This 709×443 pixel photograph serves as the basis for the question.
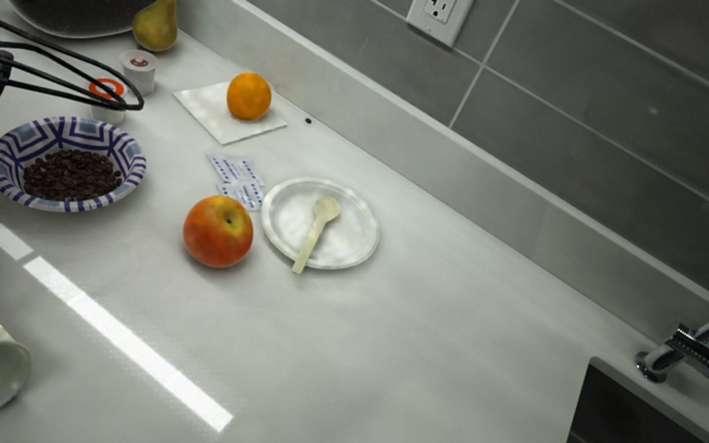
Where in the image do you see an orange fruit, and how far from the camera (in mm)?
[246, 91], 707 mm

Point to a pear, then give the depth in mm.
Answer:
(158, 24), 745 mm

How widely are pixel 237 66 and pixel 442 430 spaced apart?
24.58 inches

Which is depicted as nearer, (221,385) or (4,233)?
(221,385)

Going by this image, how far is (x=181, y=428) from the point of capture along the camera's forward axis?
17.30 inches

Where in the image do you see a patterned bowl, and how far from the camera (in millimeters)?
(125,167), 594 millimeters

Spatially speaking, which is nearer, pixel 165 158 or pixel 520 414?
pixel 520 414

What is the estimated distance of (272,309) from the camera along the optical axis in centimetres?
54.5

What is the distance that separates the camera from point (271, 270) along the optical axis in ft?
1.899

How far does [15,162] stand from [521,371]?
61.2cm

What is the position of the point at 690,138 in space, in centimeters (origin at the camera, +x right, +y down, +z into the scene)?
(36.8, -9.1, 55.5)

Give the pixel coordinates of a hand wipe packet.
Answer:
[242,171]

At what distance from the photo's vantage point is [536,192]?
0.664 metres

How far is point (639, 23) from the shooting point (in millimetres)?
525

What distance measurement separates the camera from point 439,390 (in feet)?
1.770

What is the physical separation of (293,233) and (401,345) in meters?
0.186

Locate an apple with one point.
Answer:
(211, 224)

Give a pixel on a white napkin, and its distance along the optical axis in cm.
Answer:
(222, 121), 72.3 cm

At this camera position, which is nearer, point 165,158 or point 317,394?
point 317,394

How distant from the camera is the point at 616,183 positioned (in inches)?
24.46

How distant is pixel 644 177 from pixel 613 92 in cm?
11.1

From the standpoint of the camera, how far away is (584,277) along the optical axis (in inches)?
27.21

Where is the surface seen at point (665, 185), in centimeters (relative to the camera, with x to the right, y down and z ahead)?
(36.4, -4.3, 59.3)
